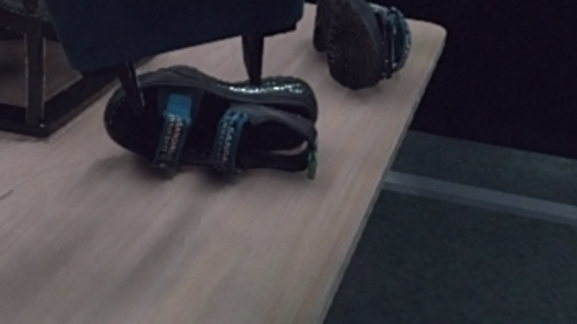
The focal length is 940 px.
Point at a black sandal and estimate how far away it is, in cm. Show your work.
Pixel: (277, 117)
Edge pixels: (105, 110), (317, 130)
Apparent size = √((317 - 105)² + (130 - 110)²) = 213 px
Real size ≈ 17.1 cm
Depth = focal length × real size / apparent size = 940 × 17.1 / 213 = 75.5 cm
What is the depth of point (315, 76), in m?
1.004
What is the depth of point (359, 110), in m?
0.927
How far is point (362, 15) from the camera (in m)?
0.938
